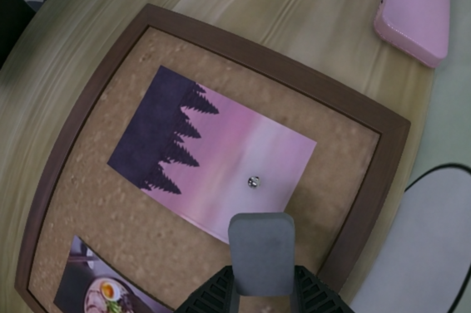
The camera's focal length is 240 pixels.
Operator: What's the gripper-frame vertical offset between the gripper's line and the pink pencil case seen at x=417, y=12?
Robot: 15.1 cm up
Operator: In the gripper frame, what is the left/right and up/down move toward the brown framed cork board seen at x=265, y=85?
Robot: 0.0 cm to the right, 6.5 cm up
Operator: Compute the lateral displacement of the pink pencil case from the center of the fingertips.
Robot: 17.3 cm to the right
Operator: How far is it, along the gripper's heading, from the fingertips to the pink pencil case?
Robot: around 18.2 cm
